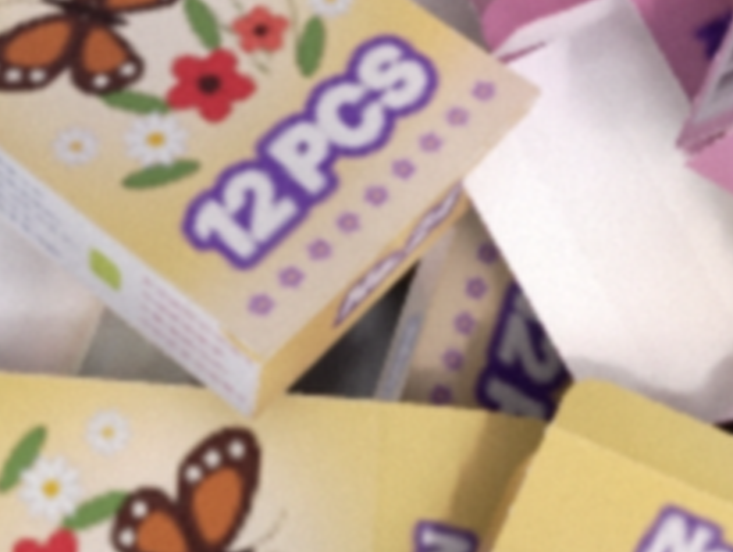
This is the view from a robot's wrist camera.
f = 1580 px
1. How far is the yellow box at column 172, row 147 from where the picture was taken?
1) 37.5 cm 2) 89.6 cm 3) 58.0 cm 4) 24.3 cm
4)
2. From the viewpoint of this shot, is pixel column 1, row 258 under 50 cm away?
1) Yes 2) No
1)
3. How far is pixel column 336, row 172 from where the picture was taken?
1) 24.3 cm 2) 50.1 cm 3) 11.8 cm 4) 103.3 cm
1)
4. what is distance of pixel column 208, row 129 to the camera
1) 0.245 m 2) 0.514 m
1)
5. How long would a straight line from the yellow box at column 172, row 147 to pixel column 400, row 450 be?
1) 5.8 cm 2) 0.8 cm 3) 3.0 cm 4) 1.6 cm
1)
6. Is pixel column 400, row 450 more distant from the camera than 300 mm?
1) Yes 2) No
2)
